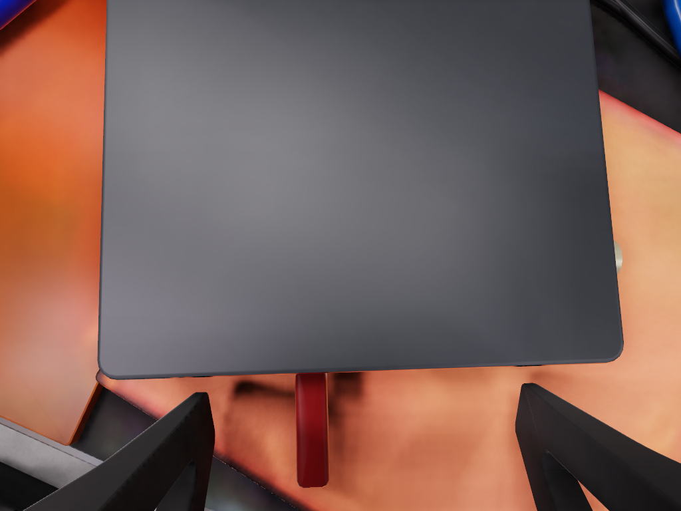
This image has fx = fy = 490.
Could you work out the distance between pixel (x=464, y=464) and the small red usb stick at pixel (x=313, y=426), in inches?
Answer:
Around 1.7 inches, point to point.
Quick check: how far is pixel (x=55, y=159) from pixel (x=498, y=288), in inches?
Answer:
Looks like 4.8 inches.
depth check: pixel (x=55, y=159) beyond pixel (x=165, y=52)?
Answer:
yes
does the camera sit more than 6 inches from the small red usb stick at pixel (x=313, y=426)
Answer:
no
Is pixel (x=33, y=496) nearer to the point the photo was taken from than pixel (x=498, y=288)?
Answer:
no
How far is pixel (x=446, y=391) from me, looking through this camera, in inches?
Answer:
Around 4.8 inches.
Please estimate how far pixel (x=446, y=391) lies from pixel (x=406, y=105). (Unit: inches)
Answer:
I'd say 2.7 inches.
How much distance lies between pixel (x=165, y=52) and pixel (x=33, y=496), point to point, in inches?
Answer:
Around 29.9 inches.
